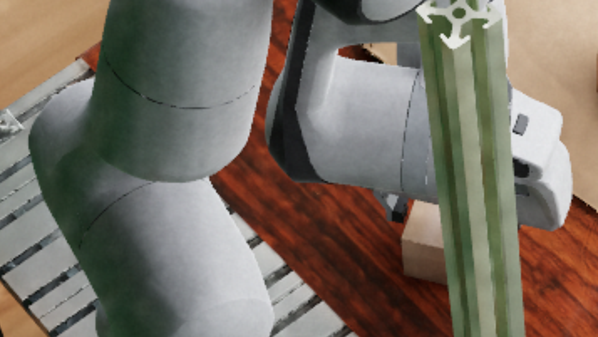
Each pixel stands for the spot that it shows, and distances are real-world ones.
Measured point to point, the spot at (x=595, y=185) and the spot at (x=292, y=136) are 1.3ft apart.
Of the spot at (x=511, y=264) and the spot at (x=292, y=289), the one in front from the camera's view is the spot at (x=511, y=264).
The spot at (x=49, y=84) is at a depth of 8.6ft.
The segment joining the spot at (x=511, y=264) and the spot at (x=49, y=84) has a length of 3.7ft.
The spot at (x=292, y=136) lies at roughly 7.2ft from the camera.
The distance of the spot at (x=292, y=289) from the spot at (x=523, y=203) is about 0.8ft.
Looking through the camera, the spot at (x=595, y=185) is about 8.2ft away.
